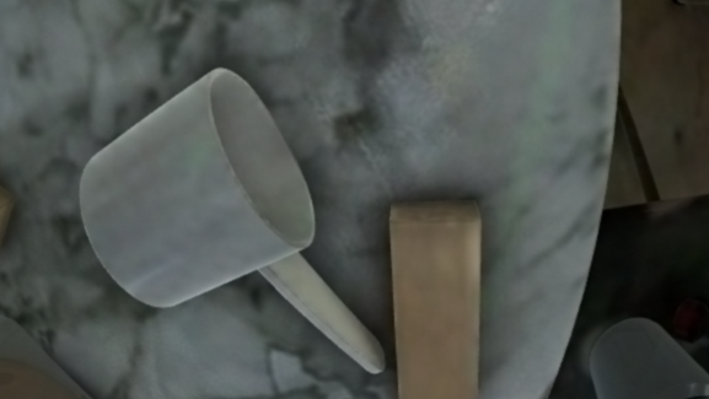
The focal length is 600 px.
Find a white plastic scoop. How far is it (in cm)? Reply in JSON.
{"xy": [202, 200], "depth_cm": 12.4}
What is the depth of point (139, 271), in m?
0.132
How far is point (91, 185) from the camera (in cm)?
13.2
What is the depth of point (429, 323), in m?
0.170
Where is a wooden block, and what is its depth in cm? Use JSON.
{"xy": [424, 231], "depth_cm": 16.1}
